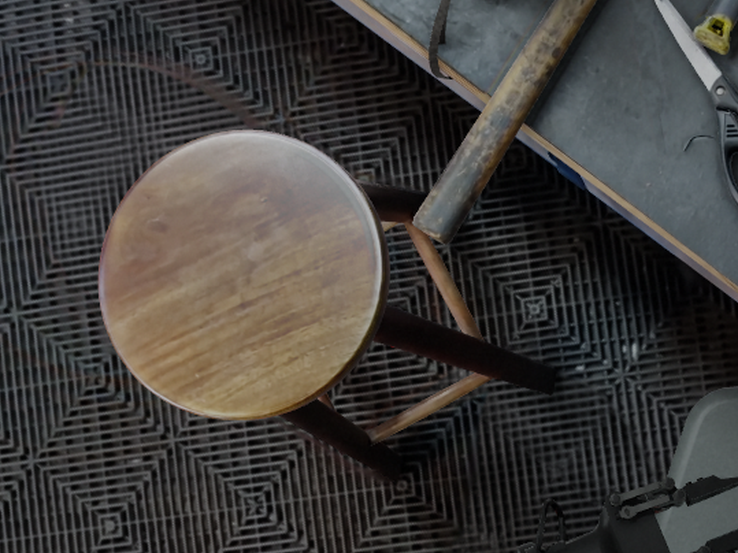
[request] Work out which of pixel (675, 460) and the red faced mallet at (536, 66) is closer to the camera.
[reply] The red faced mallet at (536, 66).
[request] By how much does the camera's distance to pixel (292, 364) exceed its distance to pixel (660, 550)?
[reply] 24 cm.
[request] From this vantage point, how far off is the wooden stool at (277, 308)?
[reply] 144 cm.
